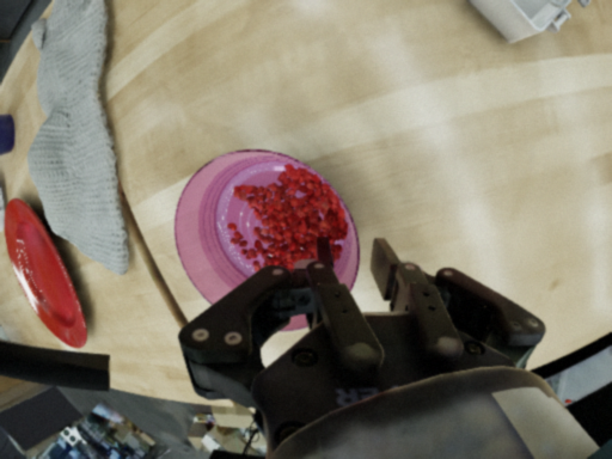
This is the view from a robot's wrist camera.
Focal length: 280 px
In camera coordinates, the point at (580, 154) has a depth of 13.7 centimetres.
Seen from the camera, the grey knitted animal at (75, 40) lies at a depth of 16.8 centimetres.
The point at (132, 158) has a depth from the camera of 21.4 centimetres.
